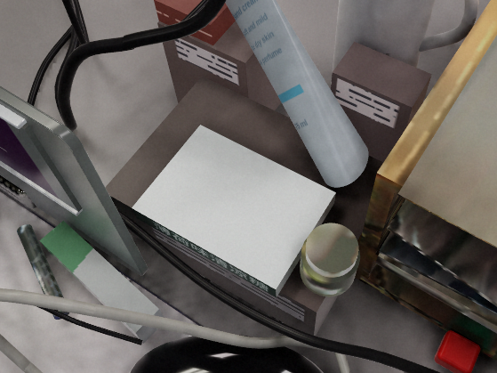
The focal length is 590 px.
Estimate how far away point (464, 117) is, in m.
0.295
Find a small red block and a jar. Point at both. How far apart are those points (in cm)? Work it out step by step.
Small red block: pixel (461, 352), depth ≈ 35.2 cm
Jar: pixel (325, 275), depth ≈ 30.6 cm
Difference across the image ≈ 10.1 cm
Depth difference = 35.2 − 30.6 = 4.6 cm
Distance = √(difference across the image² + depth difference²) = √(10.1² + 4.6²) = 11.1 cm
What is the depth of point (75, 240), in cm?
37.7
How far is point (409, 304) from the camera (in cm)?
37.2
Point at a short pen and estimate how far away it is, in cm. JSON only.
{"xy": [25, 231], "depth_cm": 39.4}
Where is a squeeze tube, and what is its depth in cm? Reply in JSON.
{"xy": [316, 113], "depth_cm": 34.8}
